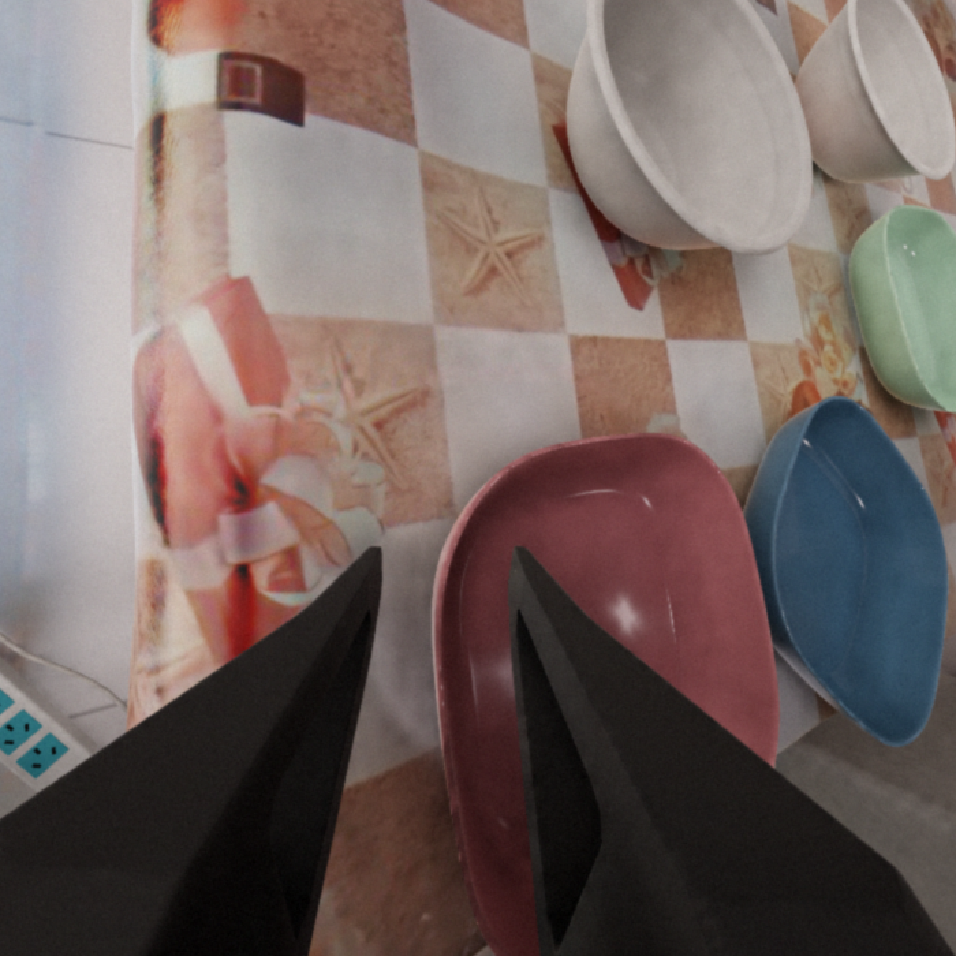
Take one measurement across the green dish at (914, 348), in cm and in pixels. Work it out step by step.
Real size ≈ 14.4 cm
Edge pixels: (891, 209), (946, 412)
Size in pixels = √((946 − 891)² + (412 − 209)²) = 210 px
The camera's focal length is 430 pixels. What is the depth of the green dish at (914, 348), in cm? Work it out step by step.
Depth = focal length × real size / size in pixels = 430 × 14.4 / 210 = 29.5 cm
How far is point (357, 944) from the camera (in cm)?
11.3
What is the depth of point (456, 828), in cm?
10.0
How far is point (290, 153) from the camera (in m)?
0.132
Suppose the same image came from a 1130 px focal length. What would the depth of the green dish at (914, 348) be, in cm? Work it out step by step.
Depth = focal length × real size / size in pixels = 1130 × 14.4 / 210 = 77.5 cm
